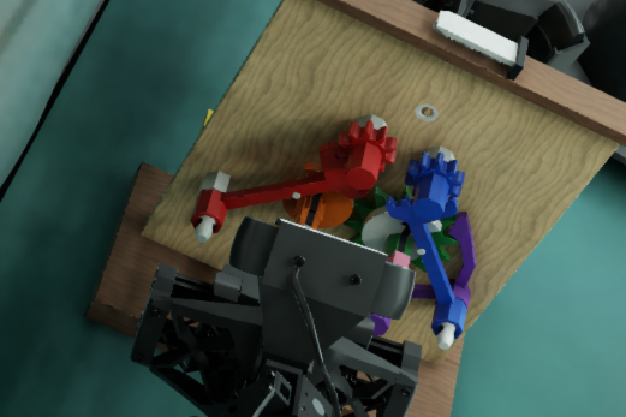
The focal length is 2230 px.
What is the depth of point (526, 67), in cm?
125.2
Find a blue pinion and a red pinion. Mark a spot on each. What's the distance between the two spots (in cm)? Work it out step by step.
Blue pinion: pixel (425, 184), depth: about 126.8 cm
Red pinion: pixel (356, 147), depth: about 126.4 cm
Gap in the image plane: about 4.5 cm
Depth gap = 126.8 - 126.4 = 0.4 cm
Distance = sqrt(gap in the image plane^2 + depth gap^2) = sqrt(4.5^2 + 0.4^2) = 4.5 cm
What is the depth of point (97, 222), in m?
1.398
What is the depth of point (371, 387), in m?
1.190
